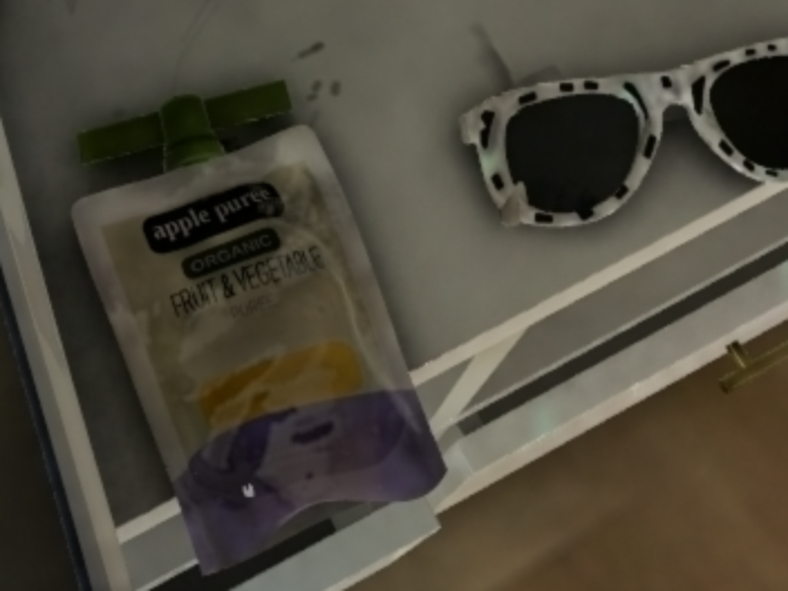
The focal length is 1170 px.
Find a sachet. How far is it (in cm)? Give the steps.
Pixel: (229, 321)
Edges: (168, 99), (323, 519)
Size in the image = √((323 − 168)² + (519 − 99)²) = 448 px
Physical size ≈ 12.9 cm
Distance from the camera = focal length × physical size ÷ size in the image = 1170 × 12.9 ÷ 448 = 33.7 cm
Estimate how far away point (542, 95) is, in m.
0.35
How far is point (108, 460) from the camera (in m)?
0.33
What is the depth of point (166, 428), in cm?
31.4
